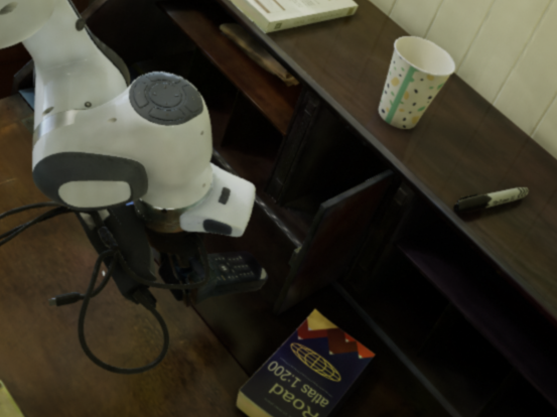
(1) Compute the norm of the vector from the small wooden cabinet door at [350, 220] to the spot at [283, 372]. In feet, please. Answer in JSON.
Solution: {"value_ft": 0.7}
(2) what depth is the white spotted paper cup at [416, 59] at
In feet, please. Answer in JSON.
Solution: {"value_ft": 4.2}
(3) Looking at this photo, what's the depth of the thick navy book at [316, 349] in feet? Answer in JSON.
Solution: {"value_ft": 4.1}
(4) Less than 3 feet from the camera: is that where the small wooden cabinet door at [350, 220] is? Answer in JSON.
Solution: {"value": false}
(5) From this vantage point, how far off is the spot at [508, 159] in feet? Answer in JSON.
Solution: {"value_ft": 4.3}
